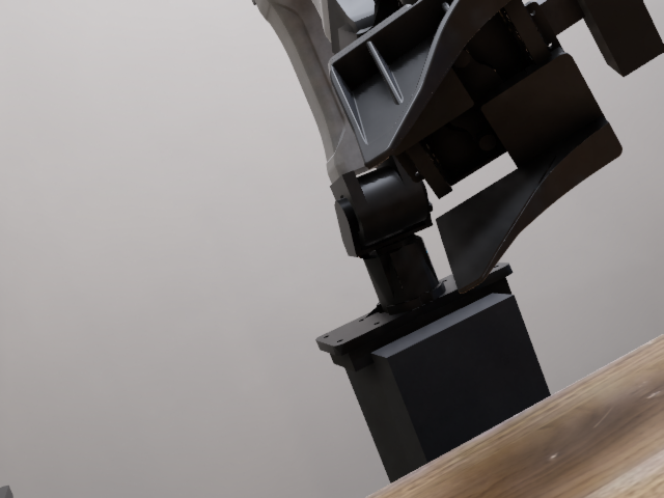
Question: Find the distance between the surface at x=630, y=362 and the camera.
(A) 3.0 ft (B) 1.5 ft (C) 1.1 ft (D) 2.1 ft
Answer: B

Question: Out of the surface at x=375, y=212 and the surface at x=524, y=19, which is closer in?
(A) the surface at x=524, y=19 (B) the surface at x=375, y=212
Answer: A

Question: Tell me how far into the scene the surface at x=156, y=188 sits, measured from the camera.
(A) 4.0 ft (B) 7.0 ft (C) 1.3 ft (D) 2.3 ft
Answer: A

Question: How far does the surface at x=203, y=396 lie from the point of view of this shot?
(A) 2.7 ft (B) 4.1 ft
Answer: B

